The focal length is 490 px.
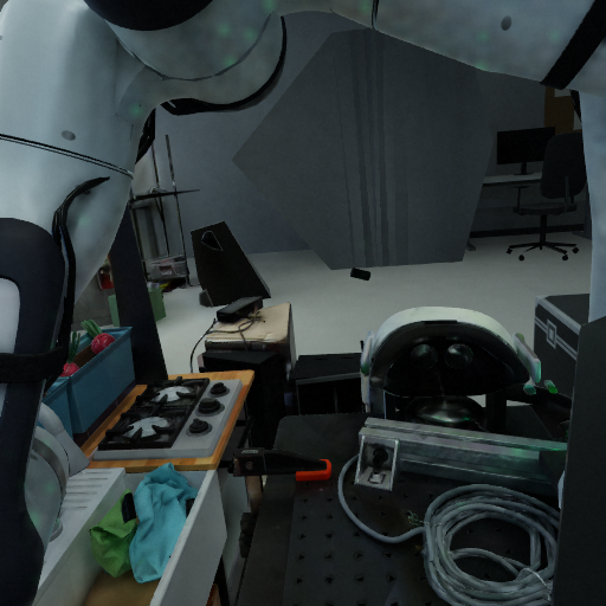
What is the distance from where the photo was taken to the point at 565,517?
0.244ft

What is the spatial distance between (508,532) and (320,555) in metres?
0.17

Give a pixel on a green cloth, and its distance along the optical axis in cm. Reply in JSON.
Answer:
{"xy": [105, 543], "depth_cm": 71.2}

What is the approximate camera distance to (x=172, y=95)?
0.37 m

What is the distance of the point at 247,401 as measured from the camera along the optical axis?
1.64 metres

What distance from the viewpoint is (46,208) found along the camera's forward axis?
12.11 inches

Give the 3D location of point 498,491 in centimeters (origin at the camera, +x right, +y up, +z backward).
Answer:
(19.0, -18.3, -47.7)

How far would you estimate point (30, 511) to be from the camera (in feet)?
1.01

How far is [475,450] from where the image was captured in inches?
19.60

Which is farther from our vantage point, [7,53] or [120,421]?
[120,421]

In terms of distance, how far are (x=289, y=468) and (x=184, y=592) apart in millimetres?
289

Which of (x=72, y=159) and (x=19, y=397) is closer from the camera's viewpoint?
(x=19, y=397)

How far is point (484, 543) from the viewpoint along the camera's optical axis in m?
0.43

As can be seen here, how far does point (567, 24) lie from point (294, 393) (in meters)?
1.43

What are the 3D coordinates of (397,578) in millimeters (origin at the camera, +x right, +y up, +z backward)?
(77, -225, -403)

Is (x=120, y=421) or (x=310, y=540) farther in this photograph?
(x=120, y=421)

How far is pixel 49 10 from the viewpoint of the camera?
0.31 m

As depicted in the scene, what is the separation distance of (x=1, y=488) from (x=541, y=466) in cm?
44.2
